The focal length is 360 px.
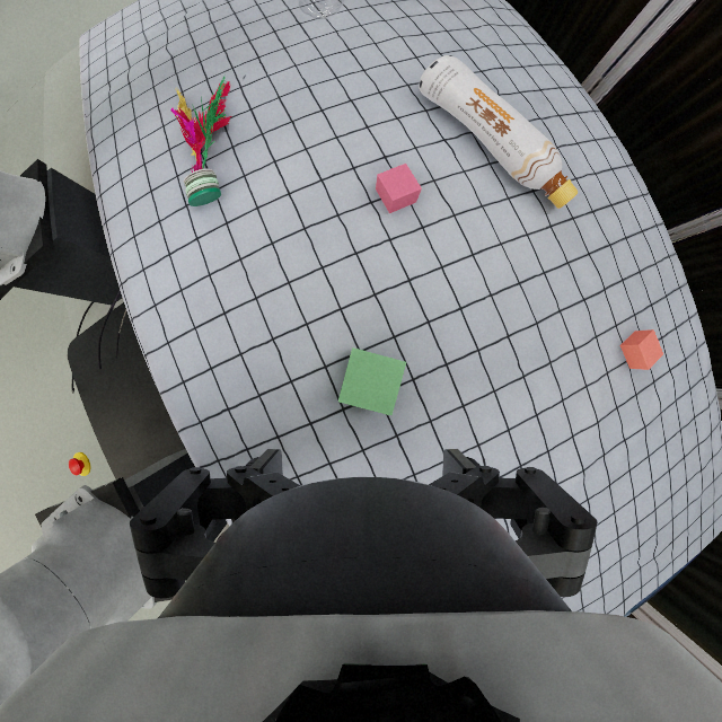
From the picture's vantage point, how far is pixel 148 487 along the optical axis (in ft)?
1.301

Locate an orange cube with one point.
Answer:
[636,348]

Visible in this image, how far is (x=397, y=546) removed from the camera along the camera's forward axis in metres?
0.039

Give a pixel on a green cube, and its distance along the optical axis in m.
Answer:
(364, 377), 0.315 m

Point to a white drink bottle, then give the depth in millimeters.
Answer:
(520, 153), 311 millimeters

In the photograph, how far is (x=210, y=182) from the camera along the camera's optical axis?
0.329m

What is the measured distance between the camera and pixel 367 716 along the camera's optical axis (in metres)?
0.010

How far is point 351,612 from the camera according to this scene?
26 mm

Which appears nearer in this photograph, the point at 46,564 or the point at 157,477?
the point at 46,564

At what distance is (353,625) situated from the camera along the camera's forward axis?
1.7 centimetres

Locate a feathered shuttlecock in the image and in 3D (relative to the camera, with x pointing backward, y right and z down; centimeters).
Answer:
[196, 184], at (-32.1, -17.3, -18.6)

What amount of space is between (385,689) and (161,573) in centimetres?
10.0

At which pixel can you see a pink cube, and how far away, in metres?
(398,196), 0.328 metres

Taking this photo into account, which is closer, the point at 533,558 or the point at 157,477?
the point at 533,558

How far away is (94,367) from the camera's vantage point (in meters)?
0.862

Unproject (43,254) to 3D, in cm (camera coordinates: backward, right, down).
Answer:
(-35.2, -44.6, -15.0)

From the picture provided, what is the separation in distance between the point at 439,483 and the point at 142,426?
3.270ft

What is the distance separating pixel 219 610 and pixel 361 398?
287mm

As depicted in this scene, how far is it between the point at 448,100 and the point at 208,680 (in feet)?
1.475

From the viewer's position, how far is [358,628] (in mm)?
17

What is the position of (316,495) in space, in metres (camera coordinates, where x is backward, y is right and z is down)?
(-0.057, -0.007, 0.022)
